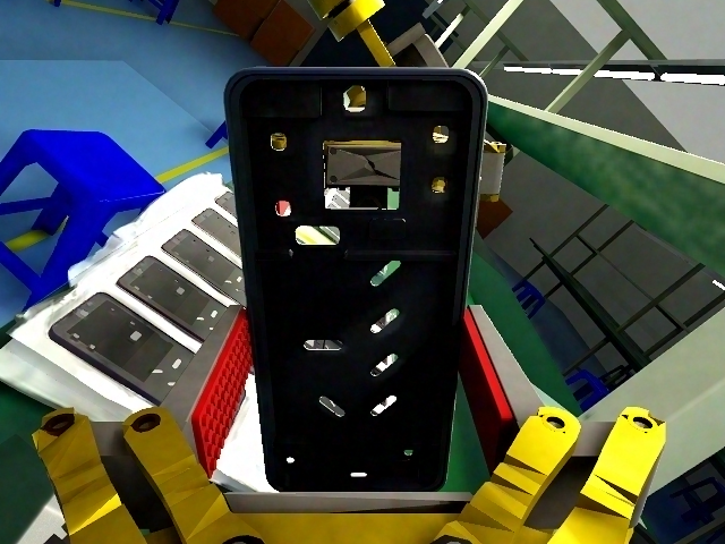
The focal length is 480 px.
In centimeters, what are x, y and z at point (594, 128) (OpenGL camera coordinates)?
(35.4, 21.9, -72.7)

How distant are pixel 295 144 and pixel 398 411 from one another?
109 mm

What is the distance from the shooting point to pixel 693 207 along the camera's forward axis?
1.935ft

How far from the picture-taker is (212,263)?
589mm

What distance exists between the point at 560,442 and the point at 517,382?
0.089ft

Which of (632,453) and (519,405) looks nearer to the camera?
(632,453)

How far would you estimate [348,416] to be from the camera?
0.619 ft

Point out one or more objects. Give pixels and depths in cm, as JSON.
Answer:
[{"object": "blue plastic stool", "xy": [90, 156], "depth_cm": 116.8}]

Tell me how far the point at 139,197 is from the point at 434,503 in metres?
1.26

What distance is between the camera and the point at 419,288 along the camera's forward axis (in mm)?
164

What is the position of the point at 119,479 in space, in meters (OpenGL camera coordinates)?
(-0.055, -0.047, -0.108)

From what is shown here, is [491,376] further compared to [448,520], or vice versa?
[491,376]

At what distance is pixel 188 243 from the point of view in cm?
58.7

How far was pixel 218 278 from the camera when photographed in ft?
1.88

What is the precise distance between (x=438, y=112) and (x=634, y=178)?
0.70m

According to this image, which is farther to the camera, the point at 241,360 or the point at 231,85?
the point at 241,360

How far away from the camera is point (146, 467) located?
9.6cm

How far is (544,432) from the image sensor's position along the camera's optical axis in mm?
105
